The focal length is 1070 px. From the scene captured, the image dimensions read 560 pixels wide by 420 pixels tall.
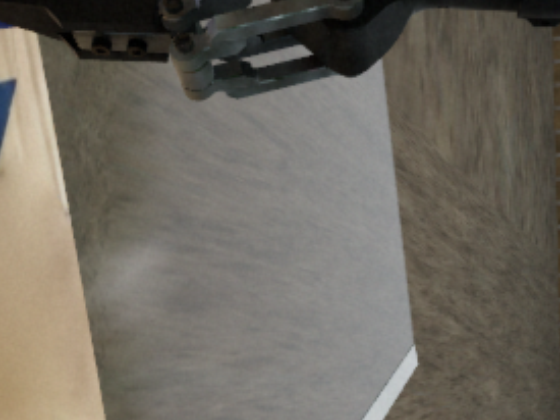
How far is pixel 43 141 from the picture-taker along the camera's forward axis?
405mm

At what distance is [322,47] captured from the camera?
1.011 ft

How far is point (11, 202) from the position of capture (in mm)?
385

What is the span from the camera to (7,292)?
1.247 ft

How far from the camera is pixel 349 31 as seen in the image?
0.961 feet

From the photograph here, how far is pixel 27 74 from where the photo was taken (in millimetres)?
398

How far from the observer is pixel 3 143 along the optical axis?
0.38m
